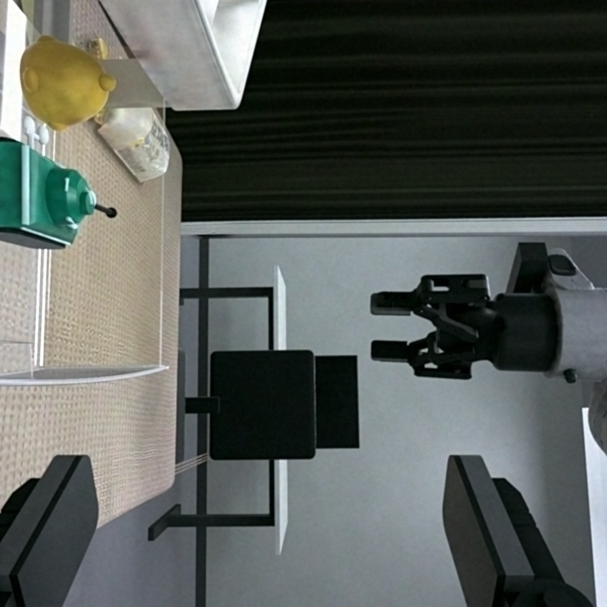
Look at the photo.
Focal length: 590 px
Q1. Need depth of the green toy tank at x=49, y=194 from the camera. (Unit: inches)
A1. 8.3 inches

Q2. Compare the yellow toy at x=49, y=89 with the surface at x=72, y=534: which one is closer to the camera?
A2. the surface at x=72, y=534

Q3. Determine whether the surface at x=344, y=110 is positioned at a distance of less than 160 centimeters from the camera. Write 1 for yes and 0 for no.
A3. 1

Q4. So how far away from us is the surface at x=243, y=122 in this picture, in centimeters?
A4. 106.6 centimeters

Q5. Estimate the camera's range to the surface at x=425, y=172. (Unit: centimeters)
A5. 112.1 centimeters

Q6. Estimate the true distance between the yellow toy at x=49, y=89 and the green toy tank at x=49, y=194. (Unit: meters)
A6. 0.049 meters

